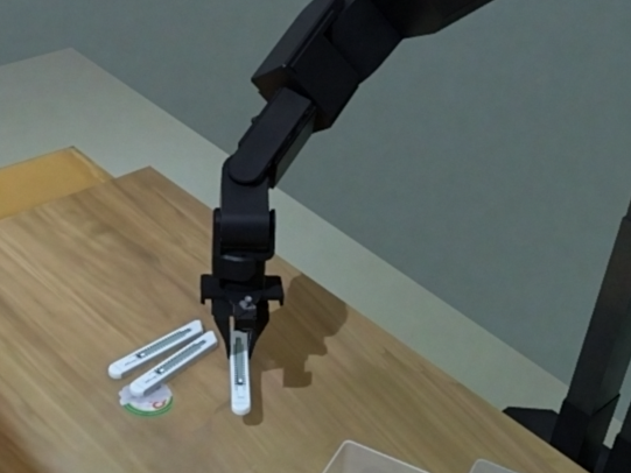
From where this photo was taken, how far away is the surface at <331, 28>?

1.43 metres

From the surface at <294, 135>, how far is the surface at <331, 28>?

0.16 metres

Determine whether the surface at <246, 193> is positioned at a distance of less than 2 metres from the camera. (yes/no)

yes

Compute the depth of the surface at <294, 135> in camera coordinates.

1.38 metres

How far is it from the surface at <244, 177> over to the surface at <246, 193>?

0.02 metres

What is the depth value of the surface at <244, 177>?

1.33 metres

